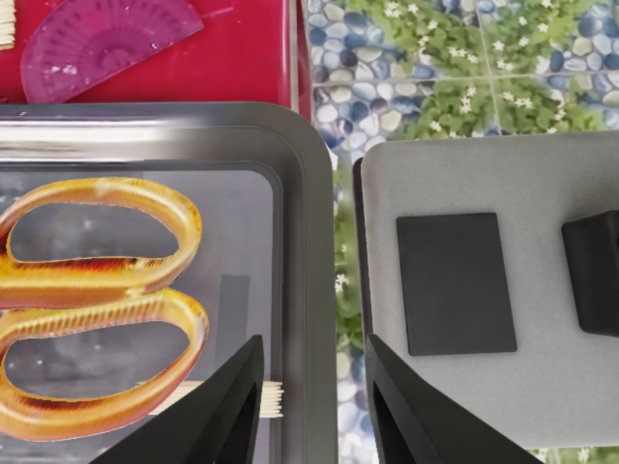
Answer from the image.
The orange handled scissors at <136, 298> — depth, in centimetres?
13.4 centimetres
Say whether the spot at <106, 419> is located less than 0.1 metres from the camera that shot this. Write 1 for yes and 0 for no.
0
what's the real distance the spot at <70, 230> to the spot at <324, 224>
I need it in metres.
0.124 metres
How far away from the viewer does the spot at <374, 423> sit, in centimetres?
9.6 centimetres
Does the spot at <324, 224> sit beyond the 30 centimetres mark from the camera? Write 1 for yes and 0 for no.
0
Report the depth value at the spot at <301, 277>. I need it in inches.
5.4 inches
